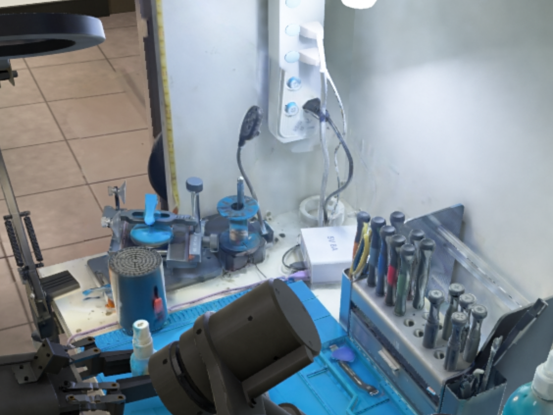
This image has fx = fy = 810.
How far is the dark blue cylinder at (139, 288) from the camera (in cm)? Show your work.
Actual span ≈ 6.1 cm
Endpoints: (112, 291), (164, 286)
Apparent span = √((164 − 112)² + (291 − 286)²) = 52 px
Depth = focal length × actual span ÷ apparent span = 810 × 6.1 ÷ 52 = 95.0 cm
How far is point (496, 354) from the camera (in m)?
0.89
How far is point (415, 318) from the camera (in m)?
0.96
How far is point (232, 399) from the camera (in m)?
0.49
